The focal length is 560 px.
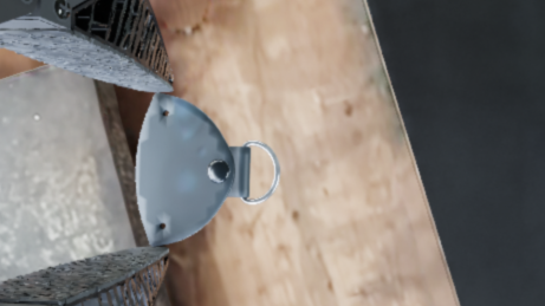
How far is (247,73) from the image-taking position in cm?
24.7

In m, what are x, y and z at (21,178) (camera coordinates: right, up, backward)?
(-0.101, -0.011, -0.258)

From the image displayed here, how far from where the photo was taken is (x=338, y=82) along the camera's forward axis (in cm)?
23.5

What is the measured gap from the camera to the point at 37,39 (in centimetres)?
14.5

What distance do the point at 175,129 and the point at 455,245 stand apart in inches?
22.22

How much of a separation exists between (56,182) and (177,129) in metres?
0.079

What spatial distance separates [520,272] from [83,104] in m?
0.588

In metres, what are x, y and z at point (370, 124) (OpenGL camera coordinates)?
(0.042, 0.012, -0.231)

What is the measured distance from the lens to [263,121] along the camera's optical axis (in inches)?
9.62

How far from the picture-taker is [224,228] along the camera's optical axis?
0.247 m

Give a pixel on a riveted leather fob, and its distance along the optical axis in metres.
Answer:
(166, 169), 0.202 metres

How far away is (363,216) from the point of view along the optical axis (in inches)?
9.06

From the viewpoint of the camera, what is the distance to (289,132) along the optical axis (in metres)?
0.241

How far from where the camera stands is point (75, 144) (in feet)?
0.825
